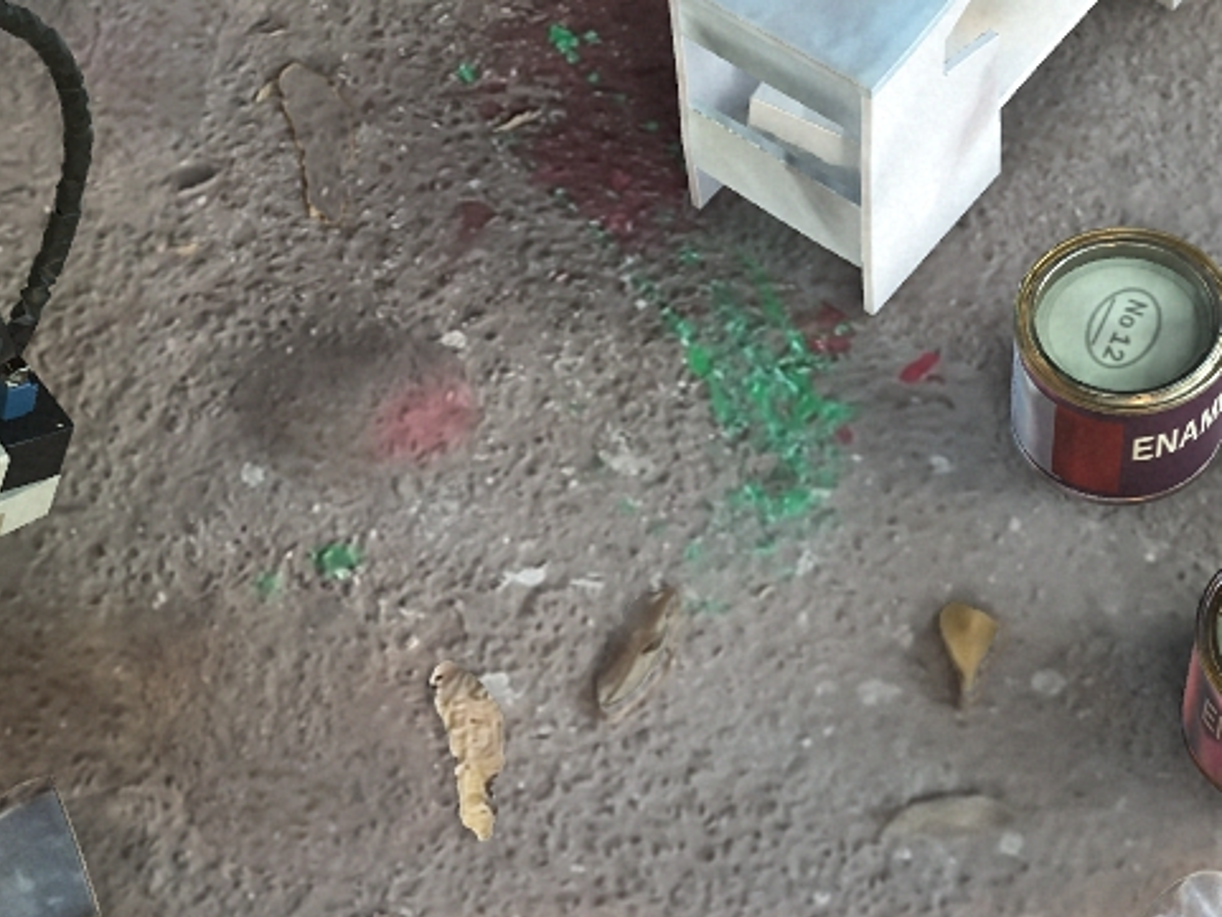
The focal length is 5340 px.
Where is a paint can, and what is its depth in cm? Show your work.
Position in the image: (1111, 301)
Edge pixels: (1115, 226), (1115, 505)
Span in pixels = 505 − 226 = 279 px
Actual span ≈ 10.2 cm
Depth = focal length × actual span ÷ span in pixels = 5340 × 10.2 ÷ 279 = 195.2 cm
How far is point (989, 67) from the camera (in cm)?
197.5
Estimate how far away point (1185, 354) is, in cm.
193.6
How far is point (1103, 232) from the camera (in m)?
1.958
